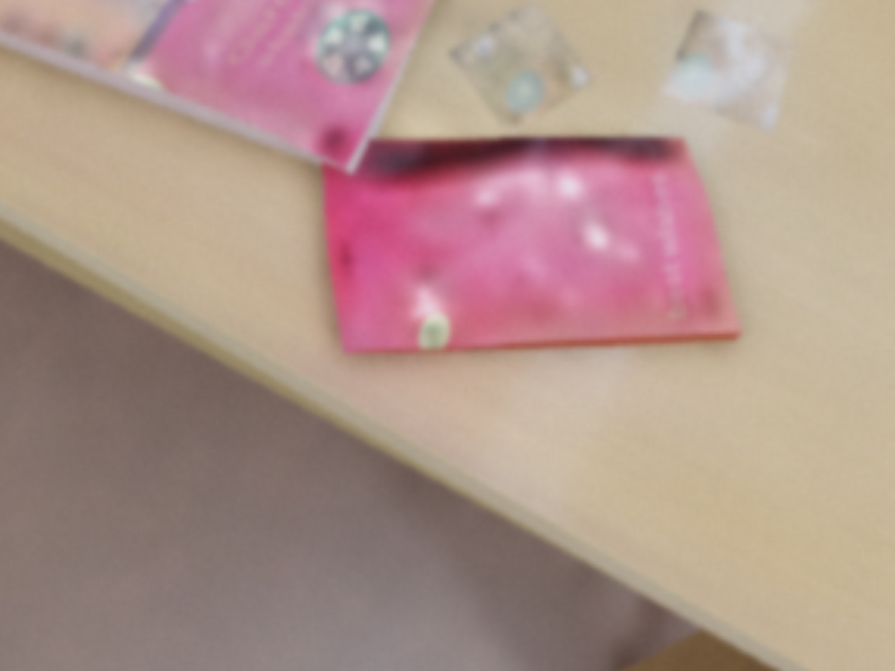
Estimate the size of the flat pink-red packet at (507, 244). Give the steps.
Real span ≈ 20.7 cm
Opposite edges: (328, 244), (720, 244)
Apparent span = 720 − 328 = 392 px
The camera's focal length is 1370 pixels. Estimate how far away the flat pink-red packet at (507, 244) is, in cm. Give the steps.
Distance from the camera = focal length × real span / apparent span = 1370 × 20.7 / 392 = 72.3 cm
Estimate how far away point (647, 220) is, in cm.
72.8
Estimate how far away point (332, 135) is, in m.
0.72
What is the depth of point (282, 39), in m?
0.75
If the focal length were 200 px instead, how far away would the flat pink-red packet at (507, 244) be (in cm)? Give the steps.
Distance from the camera = focal length × real span / apparent span = 200 × 20.7 / 392 = 10.6 cm
